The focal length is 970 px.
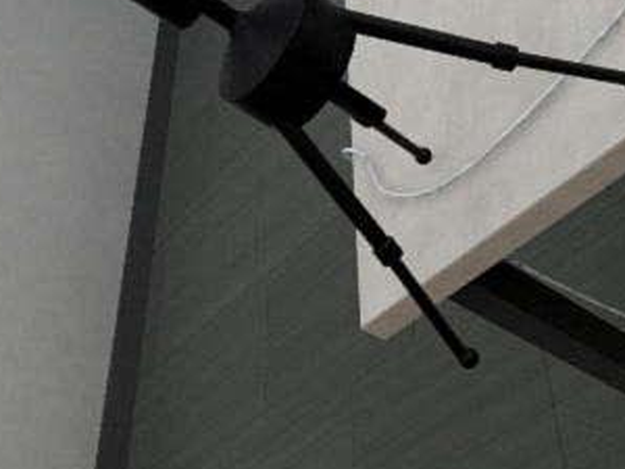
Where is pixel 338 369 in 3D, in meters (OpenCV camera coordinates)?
(0.058, 0.293, 2.102)

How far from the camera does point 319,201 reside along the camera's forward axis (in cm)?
249.6

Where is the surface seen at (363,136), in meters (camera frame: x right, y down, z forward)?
(0.045, -0.084, 0.851)

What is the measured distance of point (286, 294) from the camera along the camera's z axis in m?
2.427

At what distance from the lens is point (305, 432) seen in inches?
82.76

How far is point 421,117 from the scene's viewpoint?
0.787 m

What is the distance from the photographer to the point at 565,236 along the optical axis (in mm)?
1701

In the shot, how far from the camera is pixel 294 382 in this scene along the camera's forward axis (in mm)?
2223

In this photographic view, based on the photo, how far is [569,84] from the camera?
65.1 centimetres

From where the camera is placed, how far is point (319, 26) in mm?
527

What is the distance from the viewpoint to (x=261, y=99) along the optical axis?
0.534m
